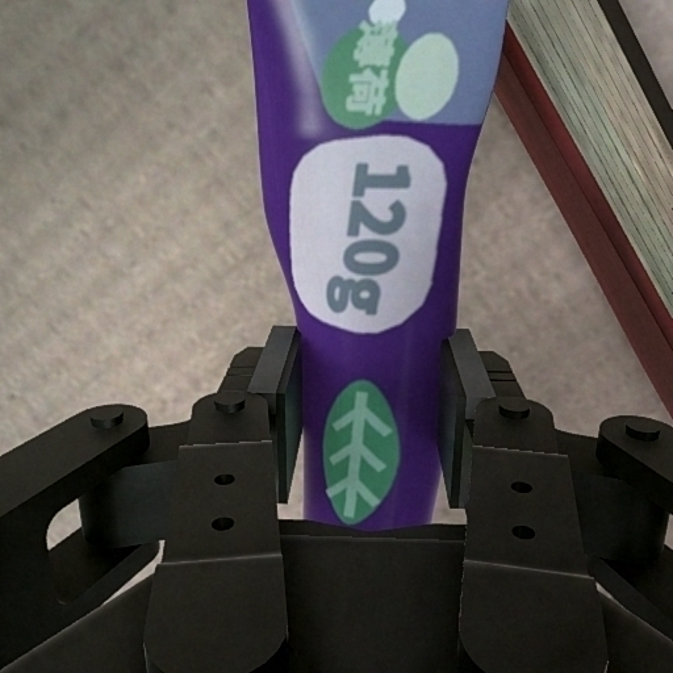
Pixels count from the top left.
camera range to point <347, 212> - 0.14 m
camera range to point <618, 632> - 0.07 m
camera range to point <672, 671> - 0.07 m
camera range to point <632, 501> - 0.11 m
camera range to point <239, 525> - 0.08 m
